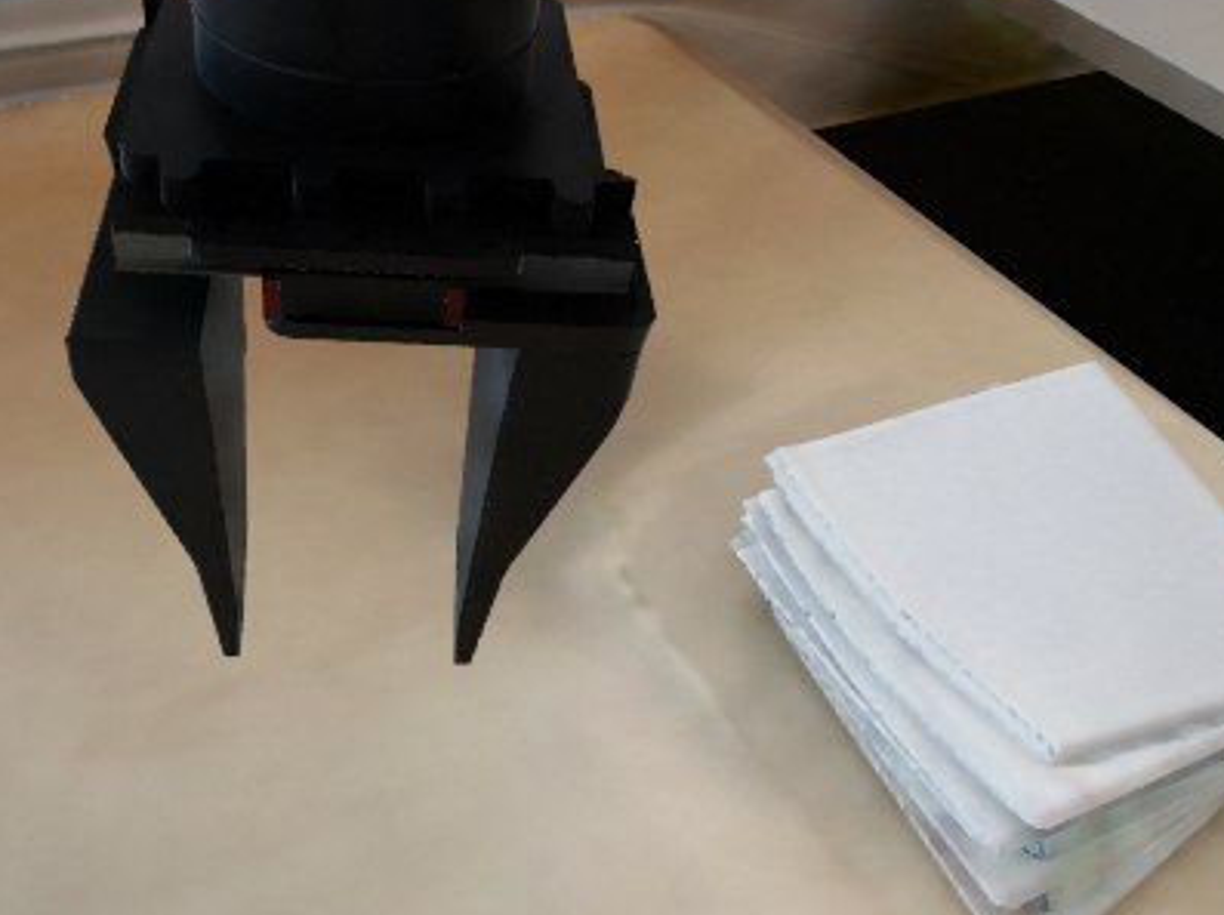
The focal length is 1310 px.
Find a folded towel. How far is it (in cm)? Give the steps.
Pixel: (1160, 651)
Edge pixels: (897, 416), (1198, 758)
Span in the image = sqrt((1198 - 897)**2 + (758 - 416)**2) = 456 px
Actual span ~ 15.8 cm
Depth = focal length * actual span / span in the image = 1310 * 15.8 / 456 = 45.4 cm
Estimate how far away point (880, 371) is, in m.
0.665
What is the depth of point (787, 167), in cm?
81.3
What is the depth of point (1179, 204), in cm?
108.2
